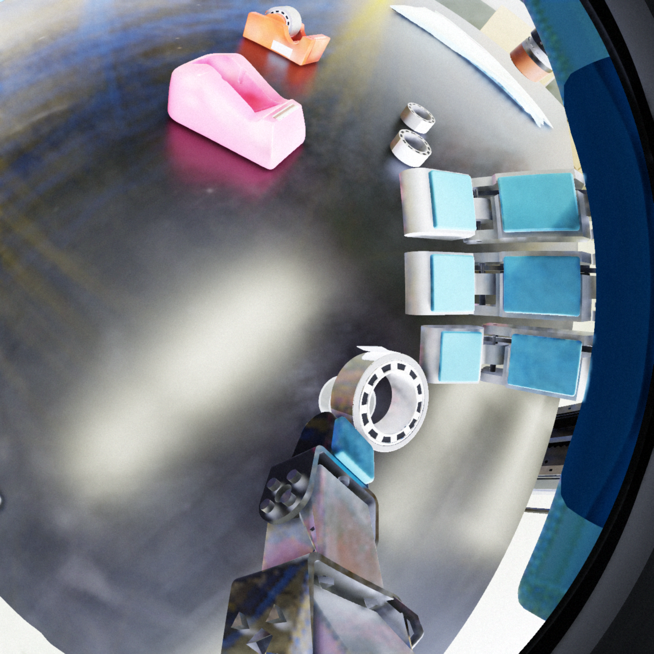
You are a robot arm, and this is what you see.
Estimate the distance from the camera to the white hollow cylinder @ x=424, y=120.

10.8 inches or so.

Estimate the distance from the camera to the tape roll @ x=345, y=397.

4.7 inches or so.

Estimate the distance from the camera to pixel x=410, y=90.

13.0 inches or so.

